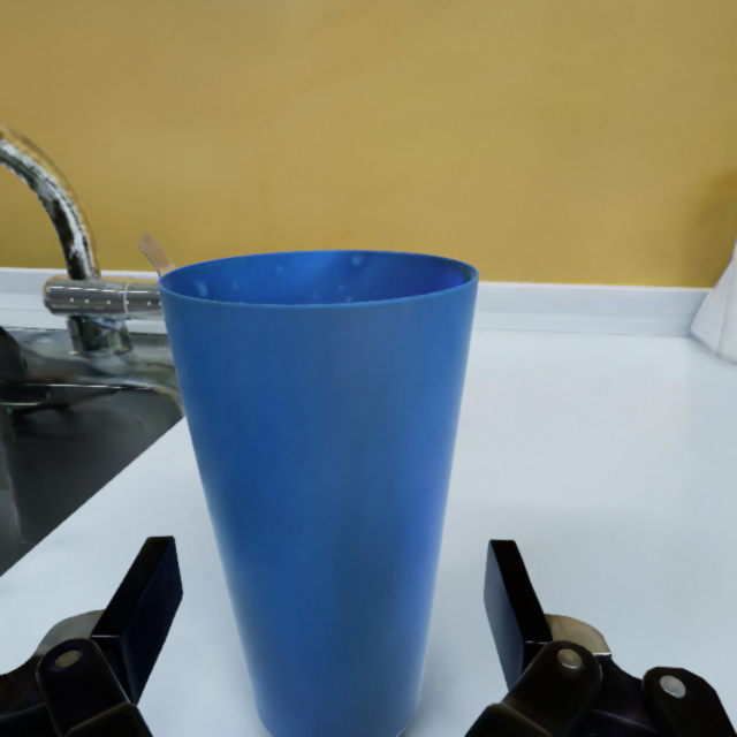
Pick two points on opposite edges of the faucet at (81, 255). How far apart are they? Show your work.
Physical size ≈ 23.2 cm
Edges: (15, 128), (131, 351)
Size in the image = √((131 − 15)² + (351 − 128)²) = 251 px
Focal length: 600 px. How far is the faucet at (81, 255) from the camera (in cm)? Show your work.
Distance = focal length × physical size ÷ size in the image = 600 × 23.2 ÷ 251 = 55.5 cm
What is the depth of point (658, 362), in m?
0.555
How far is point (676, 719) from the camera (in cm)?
10.6
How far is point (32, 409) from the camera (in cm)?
56.4
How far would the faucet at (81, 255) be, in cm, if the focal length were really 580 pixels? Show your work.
Distance = focal length × physical size ÷ size in the image = 580 × 23.2 ÷ 251 = 53.6 cm
